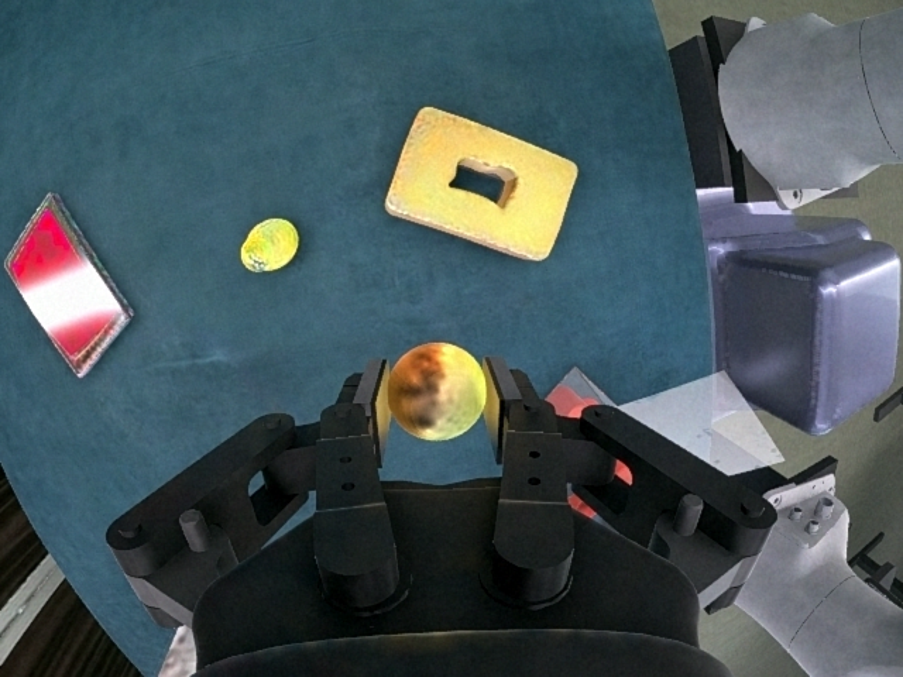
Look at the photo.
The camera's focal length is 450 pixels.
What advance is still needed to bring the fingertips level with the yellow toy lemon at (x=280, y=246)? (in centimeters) 12.7 cm
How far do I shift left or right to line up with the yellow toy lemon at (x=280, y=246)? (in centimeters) Left by 9.4 cm
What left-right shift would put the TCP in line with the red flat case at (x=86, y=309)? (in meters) Left by 0.261 m
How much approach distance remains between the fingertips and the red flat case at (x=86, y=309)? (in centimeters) 12.3 cm
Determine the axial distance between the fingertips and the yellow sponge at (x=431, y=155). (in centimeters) 13.8 cm
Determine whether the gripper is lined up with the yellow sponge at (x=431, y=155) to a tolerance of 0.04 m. No
